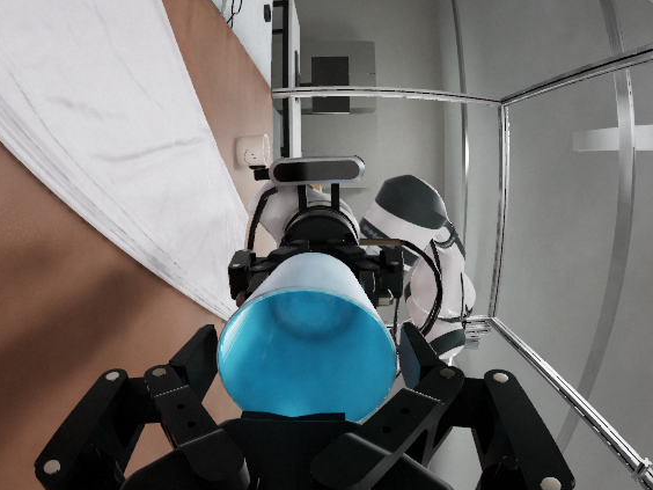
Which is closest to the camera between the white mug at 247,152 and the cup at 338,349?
The cup
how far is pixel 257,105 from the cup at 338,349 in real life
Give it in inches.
About 45.2 inches
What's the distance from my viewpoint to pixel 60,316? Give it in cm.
About 24.2 centimetres
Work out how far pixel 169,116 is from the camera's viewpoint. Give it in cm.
About 45.6 centimetres
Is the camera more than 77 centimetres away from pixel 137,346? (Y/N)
N
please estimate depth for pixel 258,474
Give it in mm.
About 64 millimetres
